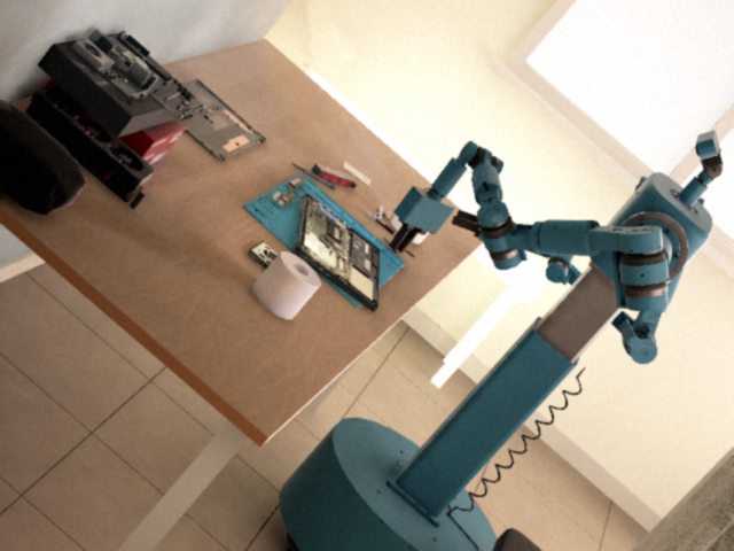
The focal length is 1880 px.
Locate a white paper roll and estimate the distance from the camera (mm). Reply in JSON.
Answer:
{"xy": [274, 284], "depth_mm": 3873}

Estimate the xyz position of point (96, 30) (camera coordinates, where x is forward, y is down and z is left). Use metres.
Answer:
(3.922, -0.509, 0.562)

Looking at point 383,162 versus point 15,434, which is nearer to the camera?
point 15,434

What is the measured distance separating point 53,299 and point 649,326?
1.59m

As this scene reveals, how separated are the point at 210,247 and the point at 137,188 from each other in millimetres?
196

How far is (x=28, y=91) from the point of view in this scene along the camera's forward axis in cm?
388.8

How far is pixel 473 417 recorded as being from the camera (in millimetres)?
4724

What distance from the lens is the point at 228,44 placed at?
5.12m

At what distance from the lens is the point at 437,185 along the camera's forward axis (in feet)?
15.31

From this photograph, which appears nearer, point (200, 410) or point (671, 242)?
point (671, 242)

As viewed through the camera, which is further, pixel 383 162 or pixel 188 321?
pixel 383 162

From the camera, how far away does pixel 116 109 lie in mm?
3774

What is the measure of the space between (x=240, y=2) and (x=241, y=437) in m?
1.72

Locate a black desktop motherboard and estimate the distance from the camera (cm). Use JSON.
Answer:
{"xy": [133, 55], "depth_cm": 404.0}

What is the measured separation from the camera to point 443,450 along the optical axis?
476.1cm

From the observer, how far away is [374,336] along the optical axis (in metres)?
4.18

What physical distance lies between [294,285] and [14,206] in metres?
0.66

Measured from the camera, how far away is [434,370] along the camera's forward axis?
6548 millimetres

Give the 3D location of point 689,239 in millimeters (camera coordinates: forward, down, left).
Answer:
(4435, -85, -760)
